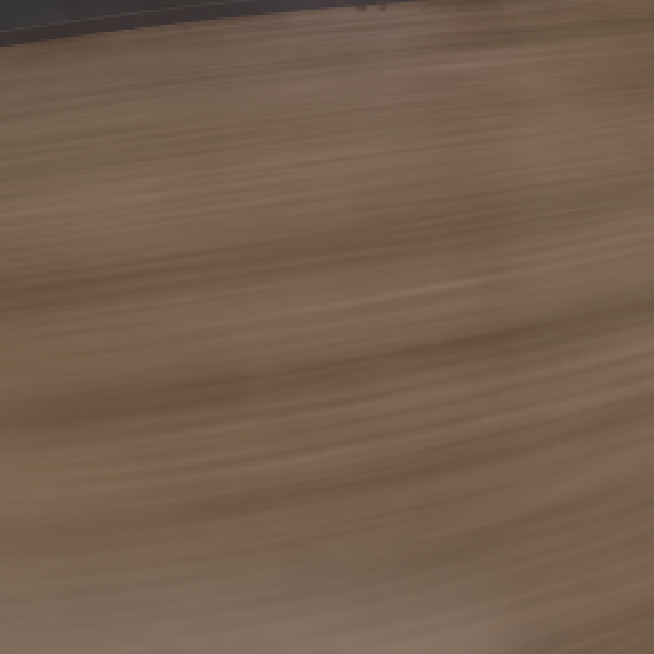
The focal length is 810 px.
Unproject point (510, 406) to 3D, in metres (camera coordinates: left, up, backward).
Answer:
(-0.032, -0.014, -0.139)

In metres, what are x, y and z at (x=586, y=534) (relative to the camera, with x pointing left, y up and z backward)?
(-0.043, -0.035, -0.127)

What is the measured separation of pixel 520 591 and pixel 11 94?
0.493 ft

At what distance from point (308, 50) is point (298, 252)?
0.062m

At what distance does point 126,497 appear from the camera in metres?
0.126

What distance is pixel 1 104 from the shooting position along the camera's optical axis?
0.171m

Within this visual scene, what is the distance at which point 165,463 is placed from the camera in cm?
12.9

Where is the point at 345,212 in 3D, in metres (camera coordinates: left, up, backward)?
(-0.004, 0.023, -0.160)

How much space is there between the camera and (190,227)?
15.6 centimetres

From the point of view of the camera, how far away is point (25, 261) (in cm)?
14.8

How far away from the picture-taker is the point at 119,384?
13.6cm

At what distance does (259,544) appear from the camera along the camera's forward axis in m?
0.123

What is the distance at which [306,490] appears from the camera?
129 millimetres

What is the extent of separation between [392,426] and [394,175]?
5.7 centimetres

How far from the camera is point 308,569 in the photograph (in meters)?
0.122

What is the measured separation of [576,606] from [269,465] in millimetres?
55
